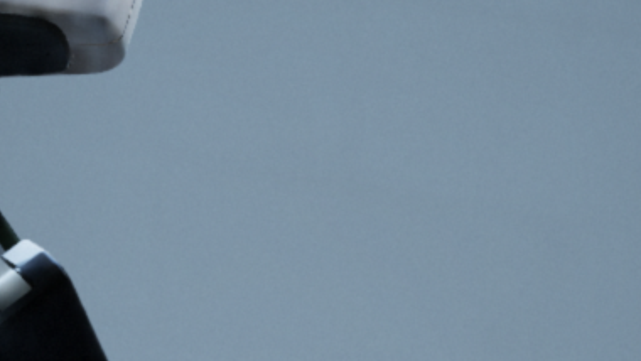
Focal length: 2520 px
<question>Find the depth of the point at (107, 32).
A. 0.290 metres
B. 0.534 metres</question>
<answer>B</answer>
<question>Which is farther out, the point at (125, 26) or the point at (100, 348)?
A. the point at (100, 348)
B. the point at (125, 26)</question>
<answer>A</answer>
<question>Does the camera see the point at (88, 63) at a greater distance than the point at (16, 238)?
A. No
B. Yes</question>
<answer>A</answer>
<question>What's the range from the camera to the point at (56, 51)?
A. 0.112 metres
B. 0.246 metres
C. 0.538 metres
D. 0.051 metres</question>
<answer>C</answer>
